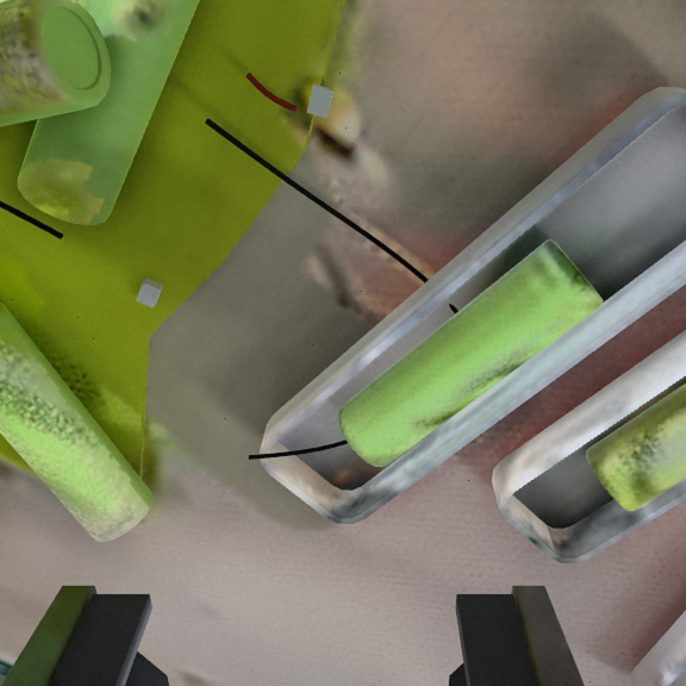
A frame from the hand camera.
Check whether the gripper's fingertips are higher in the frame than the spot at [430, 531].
no

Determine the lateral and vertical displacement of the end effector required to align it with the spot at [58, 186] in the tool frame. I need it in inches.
1.5 inches left and 2.1 inches up

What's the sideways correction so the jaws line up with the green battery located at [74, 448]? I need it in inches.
1.9 inches left

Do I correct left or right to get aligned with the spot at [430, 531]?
right

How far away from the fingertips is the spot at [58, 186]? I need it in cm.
around 7.7 centimetres

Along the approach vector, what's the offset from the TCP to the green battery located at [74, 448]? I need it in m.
around 0.041 metres

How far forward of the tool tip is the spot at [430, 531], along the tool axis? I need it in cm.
around 5.6 centimetres

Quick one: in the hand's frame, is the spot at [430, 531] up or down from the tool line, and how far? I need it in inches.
1.3 inches down

